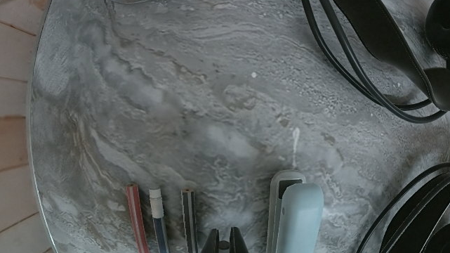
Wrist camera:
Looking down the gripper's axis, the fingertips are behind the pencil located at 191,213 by fourteen millimetres.
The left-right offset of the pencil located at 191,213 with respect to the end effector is twenty millimetres left.
